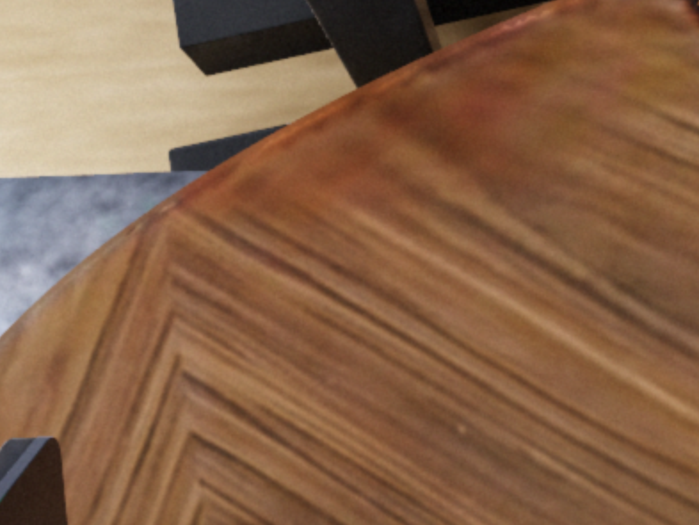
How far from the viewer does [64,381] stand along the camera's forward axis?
371 mm

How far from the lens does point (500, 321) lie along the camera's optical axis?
0.349 m

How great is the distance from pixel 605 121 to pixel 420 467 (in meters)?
0.113

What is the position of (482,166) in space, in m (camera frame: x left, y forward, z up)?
(-0.039, 0.359, 0.028)

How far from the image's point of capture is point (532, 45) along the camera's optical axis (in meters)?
0.363

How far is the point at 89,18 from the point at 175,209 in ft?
4.078

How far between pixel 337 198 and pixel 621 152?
0.085 meters

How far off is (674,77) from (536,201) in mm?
55

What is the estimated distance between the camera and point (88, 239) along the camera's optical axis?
3.134 feet

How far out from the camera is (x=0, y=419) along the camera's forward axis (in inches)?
14.68

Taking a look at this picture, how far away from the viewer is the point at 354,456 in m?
0.350

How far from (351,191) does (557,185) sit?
0.061 meters

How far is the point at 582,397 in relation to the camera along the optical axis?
34.1cm

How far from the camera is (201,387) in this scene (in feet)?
1.190

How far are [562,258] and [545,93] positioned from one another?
5.0 cm

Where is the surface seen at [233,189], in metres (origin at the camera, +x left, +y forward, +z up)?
(0.035, 0.372, 0.022)

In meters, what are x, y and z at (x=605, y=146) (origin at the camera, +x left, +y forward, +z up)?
(-0.075, 0.353, 0.034)

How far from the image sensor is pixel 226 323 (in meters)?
0.365
